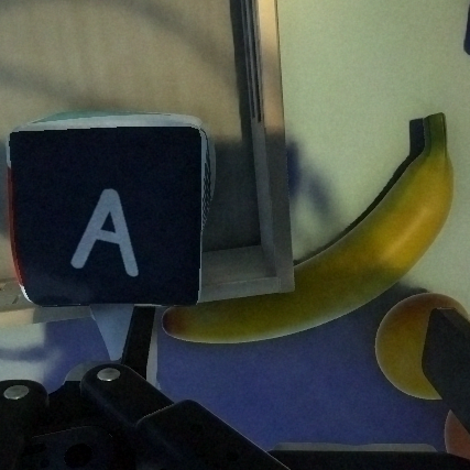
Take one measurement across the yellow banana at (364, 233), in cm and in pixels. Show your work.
Actual span ≈ 15.0 cm
Opposite edges: (218, 343), (453, 168)
Span in the image = √((453 - 218)² + (343 - 168)²) = 293 px
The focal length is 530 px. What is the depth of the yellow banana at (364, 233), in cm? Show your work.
Distance from the camera = focal length × actual span / span in the image = 530 × 15.0 / 293 = 27.1 cm
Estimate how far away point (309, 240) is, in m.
0.304
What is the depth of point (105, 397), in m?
0.105
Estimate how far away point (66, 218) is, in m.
0.208
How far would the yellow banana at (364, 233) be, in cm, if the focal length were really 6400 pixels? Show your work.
Distance from the camera = focal length × actual span / span in the image = 6400 × 15.0 / 293 = 327.6 cm
